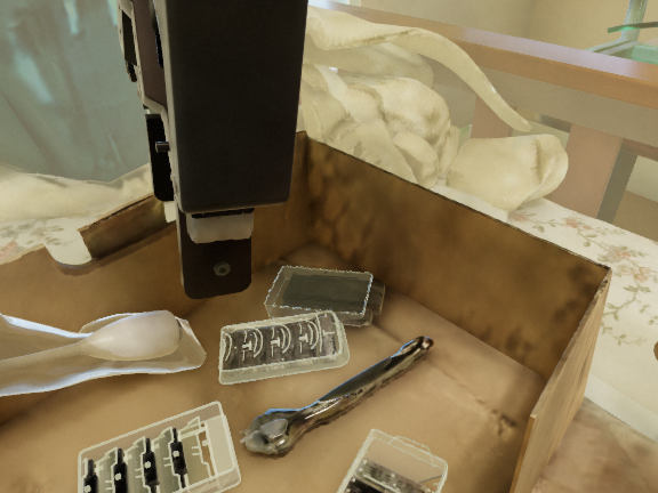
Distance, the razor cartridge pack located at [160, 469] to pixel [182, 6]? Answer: About 9.8in, straight-line.
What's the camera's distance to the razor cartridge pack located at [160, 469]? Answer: Around 10.5in.
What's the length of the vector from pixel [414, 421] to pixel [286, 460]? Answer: 3.0in
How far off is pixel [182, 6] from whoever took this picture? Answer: Depth: 3.6in.
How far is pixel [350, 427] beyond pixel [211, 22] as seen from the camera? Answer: I'd say 7.4in.
